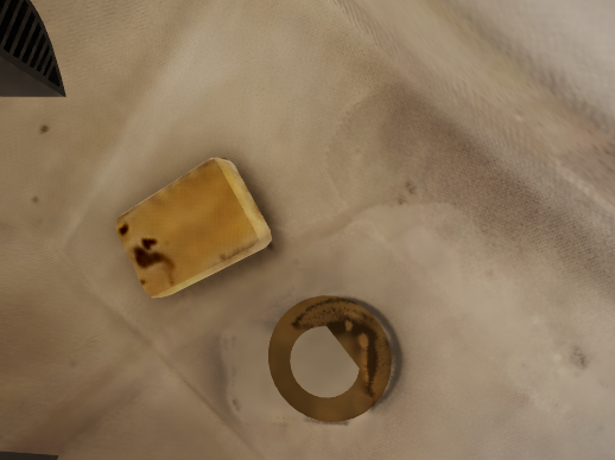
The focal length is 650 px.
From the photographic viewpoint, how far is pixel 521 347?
1.116ft

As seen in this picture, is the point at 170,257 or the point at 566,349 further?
the point at 170,257

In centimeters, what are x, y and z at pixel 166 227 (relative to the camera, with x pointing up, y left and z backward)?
(0.2, 7.8, -36.3)

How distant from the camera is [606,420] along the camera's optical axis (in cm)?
32.9

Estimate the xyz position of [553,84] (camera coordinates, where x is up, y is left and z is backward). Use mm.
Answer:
(38, -64, -168)

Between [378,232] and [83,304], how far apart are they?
0.187 meters

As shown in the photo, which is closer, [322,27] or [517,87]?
[517,87]

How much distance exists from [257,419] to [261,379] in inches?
0.95

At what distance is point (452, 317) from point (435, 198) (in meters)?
0.065

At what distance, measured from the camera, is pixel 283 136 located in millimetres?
373

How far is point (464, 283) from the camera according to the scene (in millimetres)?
348

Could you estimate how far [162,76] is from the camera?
0.392m

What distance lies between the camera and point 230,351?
389 mm

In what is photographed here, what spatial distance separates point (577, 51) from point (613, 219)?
17.4cm

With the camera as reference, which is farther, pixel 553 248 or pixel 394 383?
pixel 394 383

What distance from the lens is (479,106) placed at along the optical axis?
312 millimetres

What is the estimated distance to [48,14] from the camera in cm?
33.0
